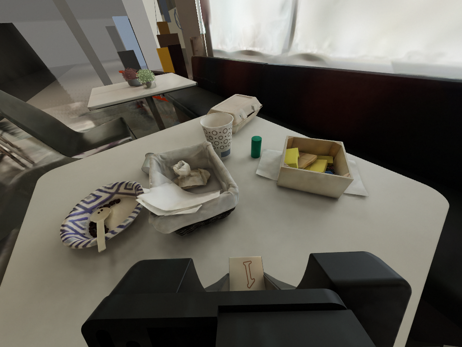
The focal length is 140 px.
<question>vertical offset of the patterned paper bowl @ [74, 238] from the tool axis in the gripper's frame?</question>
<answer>down by 4.7 centimetres</answer>
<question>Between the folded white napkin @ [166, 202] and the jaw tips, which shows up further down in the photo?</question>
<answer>the jaw tips</answer>
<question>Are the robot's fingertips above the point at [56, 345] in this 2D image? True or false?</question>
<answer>true</answer>
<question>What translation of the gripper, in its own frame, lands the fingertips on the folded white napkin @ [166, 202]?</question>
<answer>left by 11.4 centimetres, up by 3.1 centimetres, forward by 9.1 centimetres</answer>
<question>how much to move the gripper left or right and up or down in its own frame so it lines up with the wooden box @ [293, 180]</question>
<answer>right by 12.1 centimetres, up by 3.2 centimetres</answer>
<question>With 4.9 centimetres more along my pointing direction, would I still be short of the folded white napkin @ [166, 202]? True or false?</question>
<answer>true</answer>
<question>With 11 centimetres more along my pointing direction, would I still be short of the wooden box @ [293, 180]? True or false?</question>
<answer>true</answer>
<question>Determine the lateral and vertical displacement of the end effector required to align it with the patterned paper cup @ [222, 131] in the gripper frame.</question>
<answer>left by 4.1 centimetres, up by 13.9 centimetres</answer>
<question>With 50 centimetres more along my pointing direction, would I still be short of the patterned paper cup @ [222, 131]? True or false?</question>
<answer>false</answer>
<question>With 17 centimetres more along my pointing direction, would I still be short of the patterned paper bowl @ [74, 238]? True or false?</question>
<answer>false</answer>
